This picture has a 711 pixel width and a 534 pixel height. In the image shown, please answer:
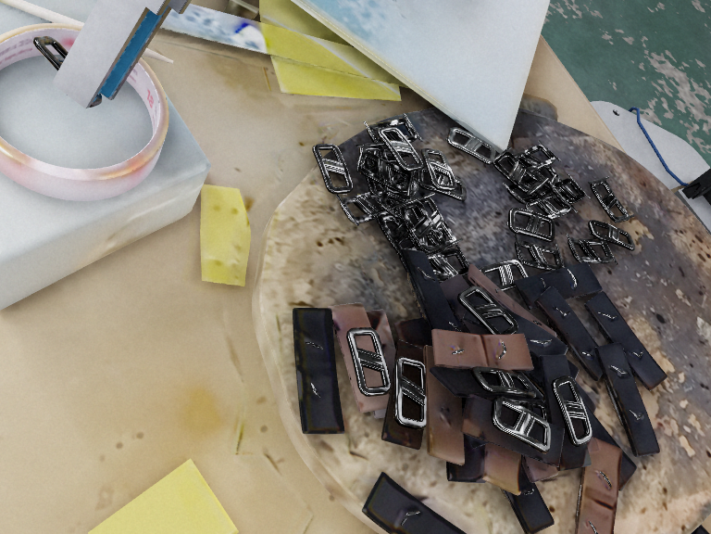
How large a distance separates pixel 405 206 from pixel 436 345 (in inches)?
3.88

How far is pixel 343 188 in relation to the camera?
0.40 meters

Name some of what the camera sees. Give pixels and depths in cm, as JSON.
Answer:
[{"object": "yellow sheet", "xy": [297, 75], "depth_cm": 45.8}, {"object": "metal buckle", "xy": [41, 43], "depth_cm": 28.0}, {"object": "yellow strip", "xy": [219, 248], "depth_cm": 36.8}]

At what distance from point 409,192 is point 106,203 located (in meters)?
0.18

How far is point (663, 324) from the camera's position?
1.520ft

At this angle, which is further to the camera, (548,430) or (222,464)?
(548,430)

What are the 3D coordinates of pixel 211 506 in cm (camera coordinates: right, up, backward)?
(-6.3, -10.5, -30.1)

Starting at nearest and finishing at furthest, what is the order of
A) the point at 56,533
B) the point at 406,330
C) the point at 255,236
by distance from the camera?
the point at 56,533, the point at 406,330, the point at 255,236

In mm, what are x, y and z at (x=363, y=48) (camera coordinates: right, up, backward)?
(5, 140, -449)

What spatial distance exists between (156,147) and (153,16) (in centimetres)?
5.5

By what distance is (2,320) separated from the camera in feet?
1.00

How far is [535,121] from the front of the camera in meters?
0.52

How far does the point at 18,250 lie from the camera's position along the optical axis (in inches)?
10.81

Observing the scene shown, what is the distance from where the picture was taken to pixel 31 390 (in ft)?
0.97

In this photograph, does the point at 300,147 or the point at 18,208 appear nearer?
the point at 18,208

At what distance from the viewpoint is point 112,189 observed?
0.30m

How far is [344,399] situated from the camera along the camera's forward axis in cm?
34.0

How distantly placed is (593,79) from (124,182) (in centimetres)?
187.6
